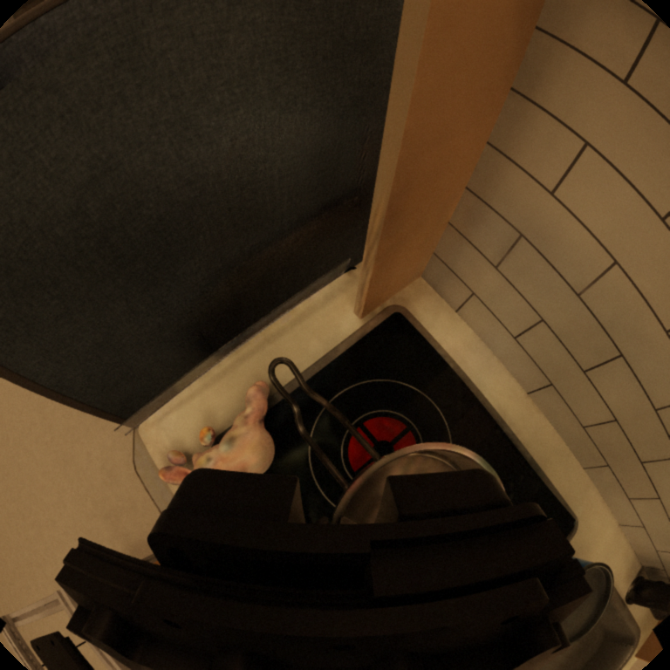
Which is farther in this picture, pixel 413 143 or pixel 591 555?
pixel 591 555

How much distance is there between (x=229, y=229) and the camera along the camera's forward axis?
326mm

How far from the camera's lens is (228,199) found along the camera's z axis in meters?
0.292

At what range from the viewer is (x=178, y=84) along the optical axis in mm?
164

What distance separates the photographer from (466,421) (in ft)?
0.732

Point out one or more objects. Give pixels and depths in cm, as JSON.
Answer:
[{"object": "pink plush toy", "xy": [242, 441], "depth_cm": 18.5}, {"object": "silver pot", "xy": [370, 480], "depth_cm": 15.6}]

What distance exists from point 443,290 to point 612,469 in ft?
0.743

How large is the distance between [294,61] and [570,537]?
0.497 meters

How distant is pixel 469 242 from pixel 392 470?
6.23 inches

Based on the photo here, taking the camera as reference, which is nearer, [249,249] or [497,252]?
[497,252]

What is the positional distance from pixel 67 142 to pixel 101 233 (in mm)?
93

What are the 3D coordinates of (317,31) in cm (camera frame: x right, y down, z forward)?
(-1.5, -27.5, 18.9)

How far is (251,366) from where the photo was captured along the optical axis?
0.781ft

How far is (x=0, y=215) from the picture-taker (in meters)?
0.126

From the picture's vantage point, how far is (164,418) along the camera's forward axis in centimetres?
21.9

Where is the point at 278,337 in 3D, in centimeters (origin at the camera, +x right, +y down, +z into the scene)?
(-4.5, 0.2, 24.8)

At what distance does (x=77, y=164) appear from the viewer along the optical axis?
155 millimetres

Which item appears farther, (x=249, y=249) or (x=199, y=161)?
(x=249, y=249)
